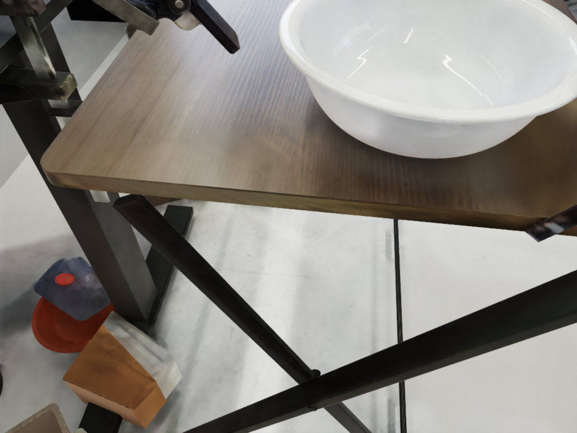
point (332, 407) depth estimate = 0.582 m.
camera range to point (337, 152) = 0.333 m.
depth to point (331, 192) = 0.305 m.
